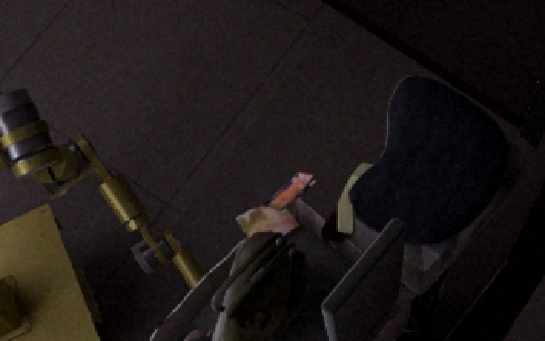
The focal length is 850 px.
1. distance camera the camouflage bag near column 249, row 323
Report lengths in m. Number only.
1.26
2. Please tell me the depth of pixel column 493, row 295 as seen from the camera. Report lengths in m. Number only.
2.48
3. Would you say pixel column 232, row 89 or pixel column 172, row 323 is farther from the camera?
pixel column 232, row 89
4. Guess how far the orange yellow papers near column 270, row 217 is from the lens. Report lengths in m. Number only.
1.53
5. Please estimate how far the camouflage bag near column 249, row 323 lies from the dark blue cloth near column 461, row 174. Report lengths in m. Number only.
0.44
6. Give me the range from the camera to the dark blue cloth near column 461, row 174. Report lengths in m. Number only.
1.43
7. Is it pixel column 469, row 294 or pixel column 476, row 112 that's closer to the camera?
pixel column 476, row 112
